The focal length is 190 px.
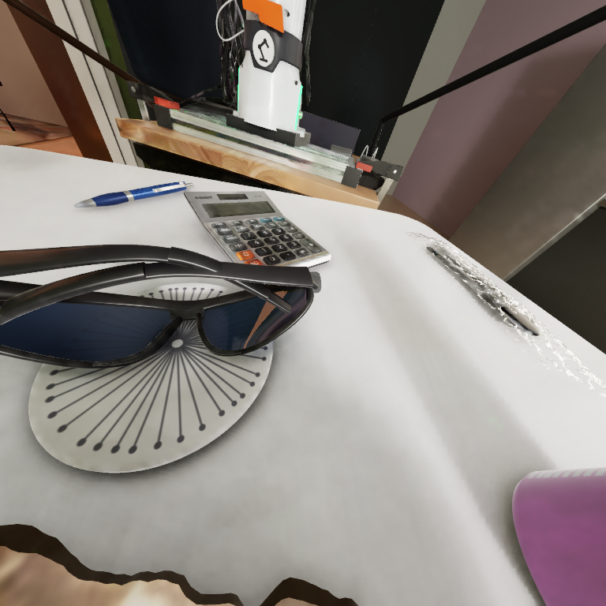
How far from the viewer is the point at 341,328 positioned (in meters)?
0.145

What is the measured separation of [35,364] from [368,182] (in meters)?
0.615

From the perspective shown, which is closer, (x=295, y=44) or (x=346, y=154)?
(x=295, y=44)

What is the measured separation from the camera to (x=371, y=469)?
8.7 cm

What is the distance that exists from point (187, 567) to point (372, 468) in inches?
3.00

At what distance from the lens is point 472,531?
0.261ft

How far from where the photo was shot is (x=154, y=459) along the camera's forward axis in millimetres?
70

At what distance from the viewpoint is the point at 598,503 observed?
0.063 m

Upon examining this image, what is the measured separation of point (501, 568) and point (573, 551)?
0.027 metres

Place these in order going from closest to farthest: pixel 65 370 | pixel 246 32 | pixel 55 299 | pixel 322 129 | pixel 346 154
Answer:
pixel 55 299
pixel 65 370
pixel 246 32
pixel 346 154
pixel 322 129

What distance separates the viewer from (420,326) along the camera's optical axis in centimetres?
16.6

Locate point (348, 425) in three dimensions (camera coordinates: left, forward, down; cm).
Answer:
(-2.4, 9.9, 6.5)

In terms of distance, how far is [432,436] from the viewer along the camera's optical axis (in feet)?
0.338

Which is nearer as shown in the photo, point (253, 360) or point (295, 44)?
point (253, 360)

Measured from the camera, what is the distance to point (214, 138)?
0.447 metres

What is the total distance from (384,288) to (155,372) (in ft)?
0.645

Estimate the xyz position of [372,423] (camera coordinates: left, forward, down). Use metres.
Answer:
(-0.038, 0.102, 0.066)
